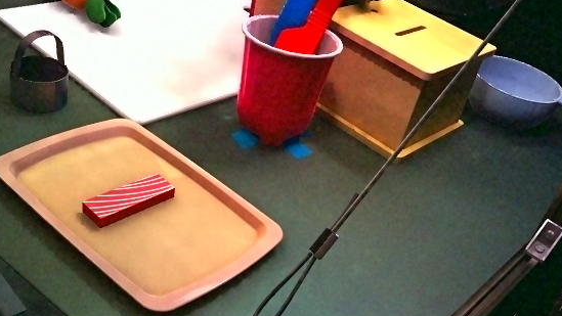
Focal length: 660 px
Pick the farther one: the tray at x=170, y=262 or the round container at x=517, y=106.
round container
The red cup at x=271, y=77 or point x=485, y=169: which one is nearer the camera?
red cup at x=271, y=77
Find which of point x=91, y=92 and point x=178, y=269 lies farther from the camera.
point x=91, y=92
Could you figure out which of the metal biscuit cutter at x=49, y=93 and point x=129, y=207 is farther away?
metal biscuit cutter at x=49, y=93
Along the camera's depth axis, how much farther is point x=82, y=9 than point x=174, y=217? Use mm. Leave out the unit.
274
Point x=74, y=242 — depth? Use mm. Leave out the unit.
493
